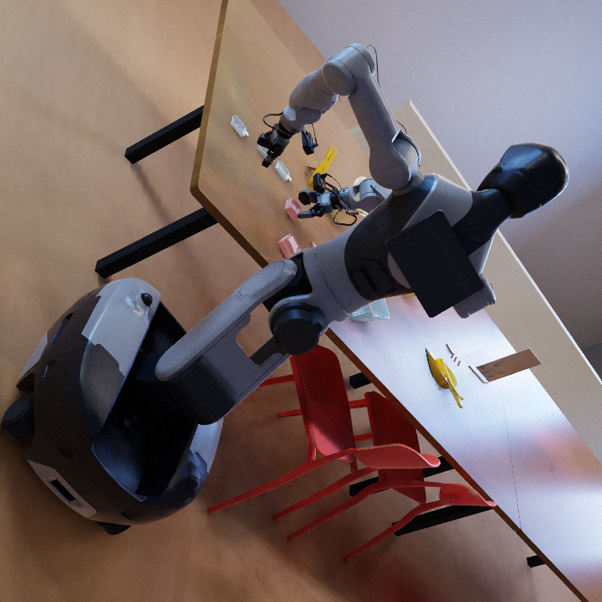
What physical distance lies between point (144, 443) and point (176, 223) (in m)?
0.76

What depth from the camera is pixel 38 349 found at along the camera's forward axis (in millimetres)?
2791

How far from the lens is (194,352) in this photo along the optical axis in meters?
2.65

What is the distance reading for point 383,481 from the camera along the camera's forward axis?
12.040 ft

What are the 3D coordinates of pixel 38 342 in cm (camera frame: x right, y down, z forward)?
(-80.8, 12.9, 288.8)

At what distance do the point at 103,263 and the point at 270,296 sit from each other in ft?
2.94

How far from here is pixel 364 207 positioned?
10.112 feet

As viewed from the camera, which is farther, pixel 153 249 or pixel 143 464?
pixel 153 249

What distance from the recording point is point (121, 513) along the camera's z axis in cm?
267.8

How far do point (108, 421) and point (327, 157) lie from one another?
4.168 ft

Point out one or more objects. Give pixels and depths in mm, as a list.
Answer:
- flat brown panel [502,366]: 4249 mm
- blue basket [368,317]: 3248 mm
- red chair [462,492]: 3579 mm

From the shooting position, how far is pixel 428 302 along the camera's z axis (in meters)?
2.55

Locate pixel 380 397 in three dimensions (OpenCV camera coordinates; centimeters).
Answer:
(33.4, 40.3, 393.0)

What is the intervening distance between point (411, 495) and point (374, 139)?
1.85m

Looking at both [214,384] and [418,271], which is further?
[214,384]

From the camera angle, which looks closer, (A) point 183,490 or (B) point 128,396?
(A) point 183,490

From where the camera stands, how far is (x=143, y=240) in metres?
3.26

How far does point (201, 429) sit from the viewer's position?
2895 mm
